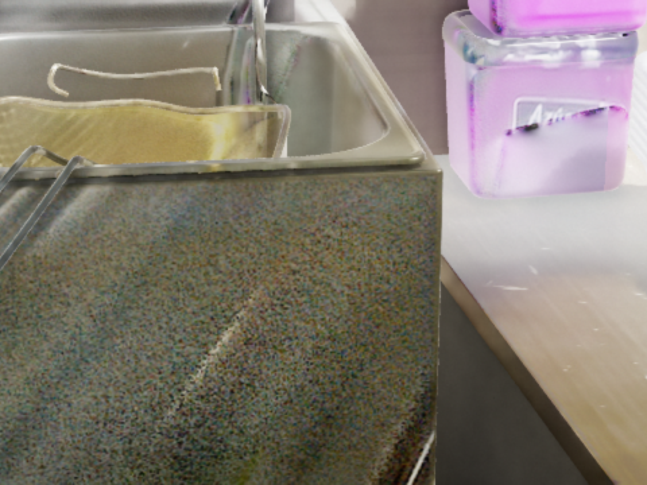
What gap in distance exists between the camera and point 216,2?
1.41 meters

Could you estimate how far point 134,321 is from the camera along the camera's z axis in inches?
44.23

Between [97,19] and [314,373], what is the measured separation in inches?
13.89

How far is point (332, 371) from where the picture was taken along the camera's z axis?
1145 mm

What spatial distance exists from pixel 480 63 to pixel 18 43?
0.32m

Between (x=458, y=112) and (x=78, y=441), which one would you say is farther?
(x=458, y=112)

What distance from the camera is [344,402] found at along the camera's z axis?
115.0 cm

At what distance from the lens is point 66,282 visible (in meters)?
1.11

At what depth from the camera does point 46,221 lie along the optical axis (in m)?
1.10

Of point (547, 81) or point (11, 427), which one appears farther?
point (547, 81)

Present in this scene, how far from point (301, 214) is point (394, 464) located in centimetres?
14.0

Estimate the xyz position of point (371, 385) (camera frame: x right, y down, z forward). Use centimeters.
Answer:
(2.4, 7.2, 115.0)

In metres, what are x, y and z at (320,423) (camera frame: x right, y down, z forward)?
(-0.002, 0.091, 1.152)

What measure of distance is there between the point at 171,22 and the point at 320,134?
11.4 cm

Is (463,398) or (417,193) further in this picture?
(463,398)

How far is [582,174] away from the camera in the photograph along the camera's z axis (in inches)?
61.81

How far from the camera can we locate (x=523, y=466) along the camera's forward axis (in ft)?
4.24

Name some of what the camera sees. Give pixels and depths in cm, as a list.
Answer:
- wire fryer basket (175, 134): 135.7 cm
- purple container (500, 117): 154.1 cm
